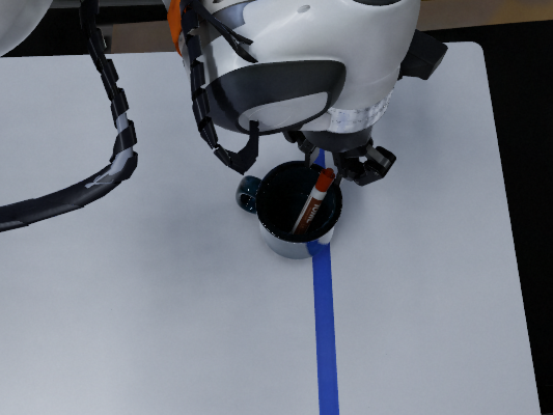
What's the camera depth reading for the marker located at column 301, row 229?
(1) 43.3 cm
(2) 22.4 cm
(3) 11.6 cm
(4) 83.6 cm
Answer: (4) 83.6 cm
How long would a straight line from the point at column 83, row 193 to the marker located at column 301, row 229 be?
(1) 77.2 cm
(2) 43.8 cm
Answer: (2) 43.8 cm
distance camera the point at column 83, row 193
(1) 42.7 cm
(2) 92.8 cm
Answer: (1) 42.7 cm
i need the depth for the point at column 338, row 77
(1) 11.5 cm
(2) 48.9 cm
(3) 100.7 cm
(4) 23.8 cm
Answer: (2) 48.9 cm
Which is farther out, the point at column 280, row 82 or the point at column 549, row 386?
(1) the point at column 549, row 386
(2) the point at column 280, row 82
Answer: (1) the point at column 549, row 386
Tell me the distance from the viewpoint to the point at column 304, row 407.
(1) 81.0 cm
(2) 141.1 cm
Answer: (1) 81.0 cm
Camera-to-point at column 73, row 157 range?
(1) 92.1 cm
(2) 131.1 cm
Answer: (1) 92.1 cm
